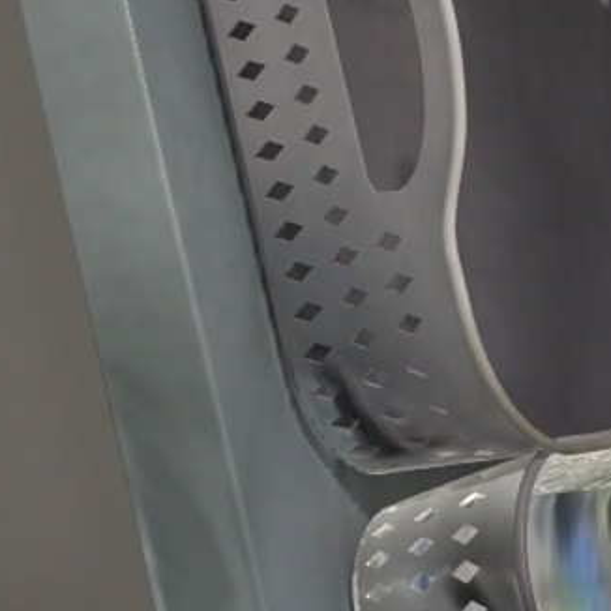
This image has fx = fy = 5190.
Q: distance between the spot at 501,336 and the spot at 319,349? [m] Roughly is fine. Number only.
0.1
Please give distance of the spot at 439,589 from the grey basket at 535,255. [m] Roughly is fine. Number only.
0.2
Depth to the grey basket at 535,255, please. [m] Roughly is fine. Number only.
1.7
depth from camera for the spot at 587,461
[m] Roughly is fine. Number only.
1.6
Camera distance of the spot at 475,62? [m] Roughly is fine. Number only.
1.7
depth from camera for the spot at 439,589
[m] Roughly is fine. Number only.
1.5
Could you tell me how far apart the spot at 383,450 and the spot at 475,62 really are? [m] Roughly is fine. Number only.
0.2
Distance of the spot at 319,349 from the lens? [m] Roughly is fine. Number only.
1.5
